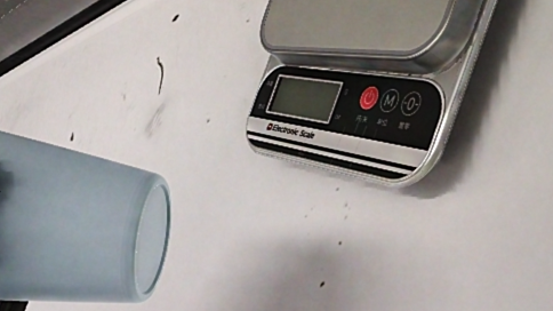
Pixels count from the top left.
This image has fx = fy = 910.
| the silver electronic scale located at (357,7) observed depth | 448 millimetres |
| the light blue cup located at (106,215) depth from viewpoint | 356 millimetres |
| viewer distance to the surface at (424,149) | 405 millimetres |
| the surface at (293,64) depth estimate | 493 millimetres |
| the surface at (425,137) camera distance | 406 millimetres |
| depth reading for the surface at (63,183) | 361 millimetres |
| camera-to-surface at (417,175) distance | 404 millimetres |
